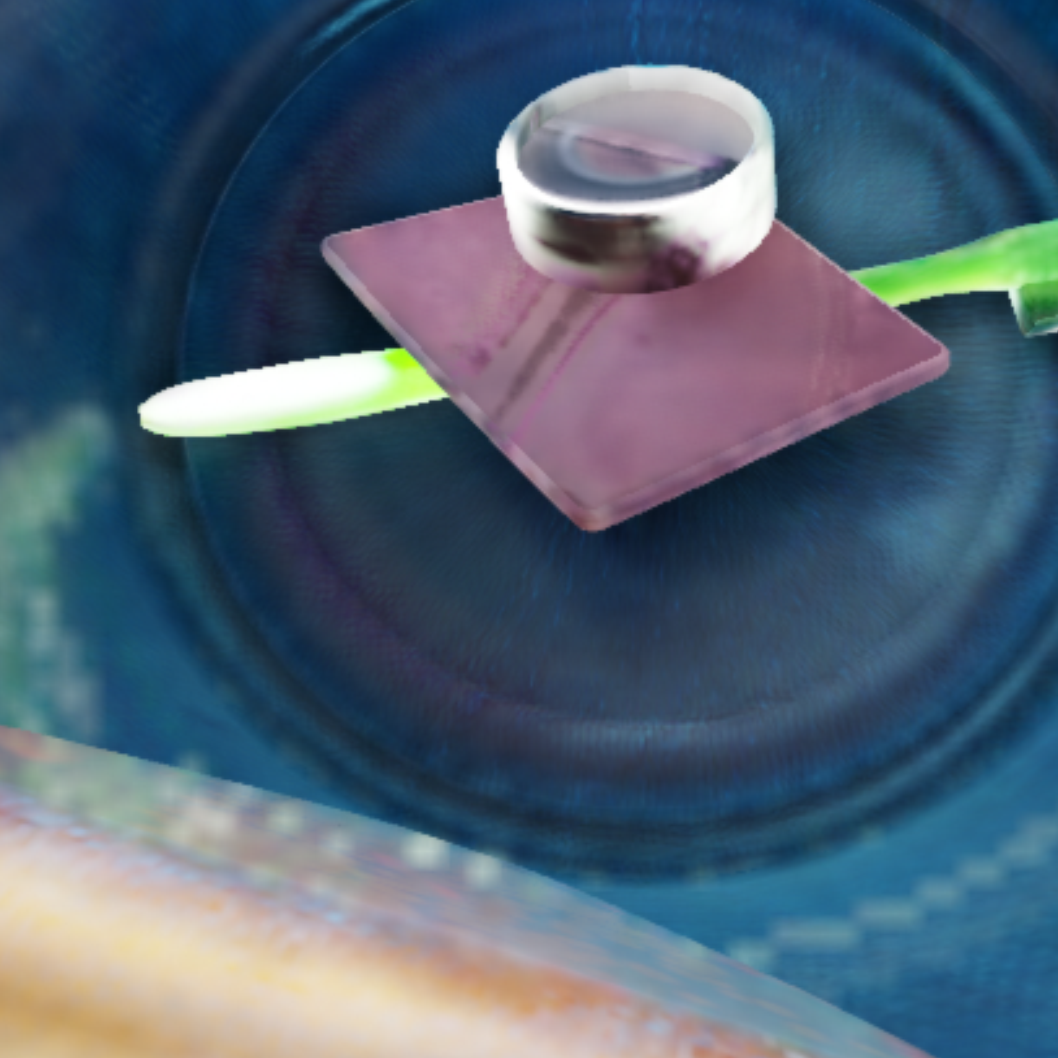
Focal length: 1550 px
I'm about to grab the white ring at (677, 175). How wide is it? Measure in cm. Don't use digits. five centimetres
